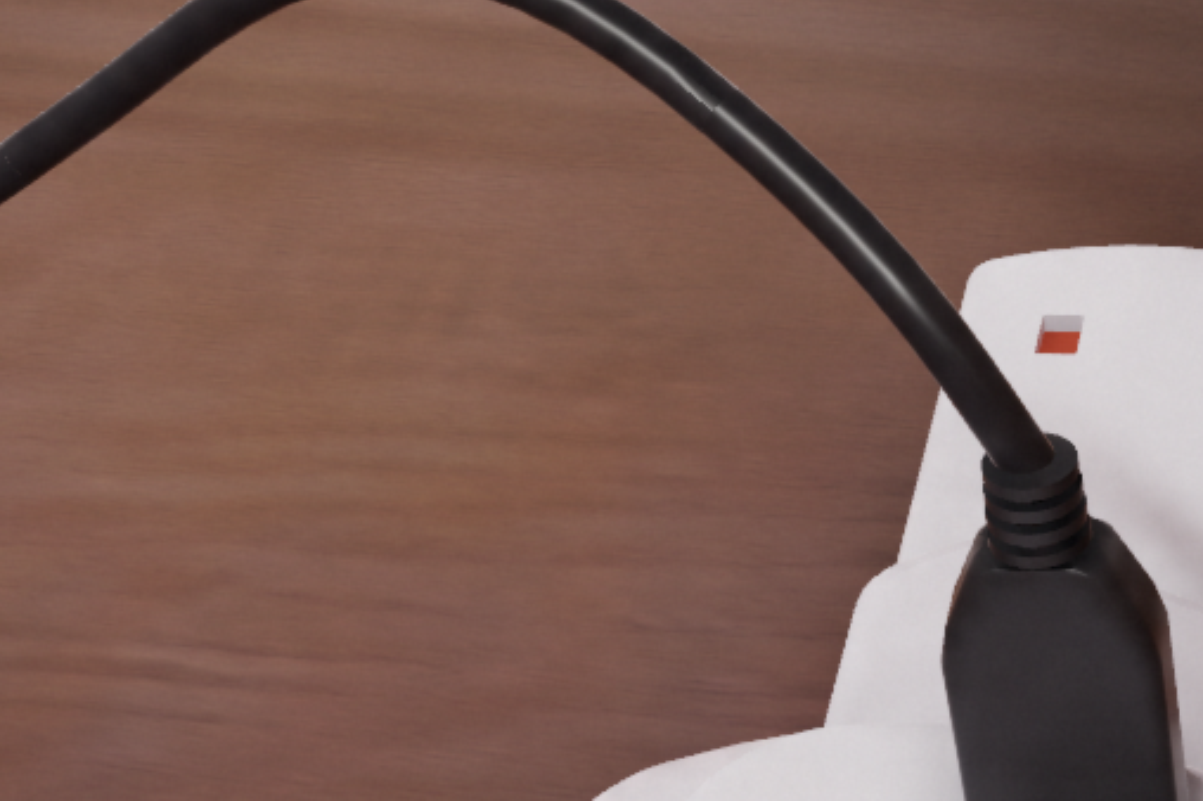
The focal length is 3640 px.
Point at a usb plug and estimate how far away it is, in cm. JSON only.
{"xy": [1066, 712], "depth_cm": 27.6}
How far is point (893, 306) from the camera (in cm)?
26.3
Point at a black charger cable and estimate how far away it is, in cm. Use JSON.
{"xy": [200, 29], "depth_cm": 28.7}
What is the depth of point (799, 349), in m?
0.444
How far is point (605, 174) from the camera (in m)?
0.479
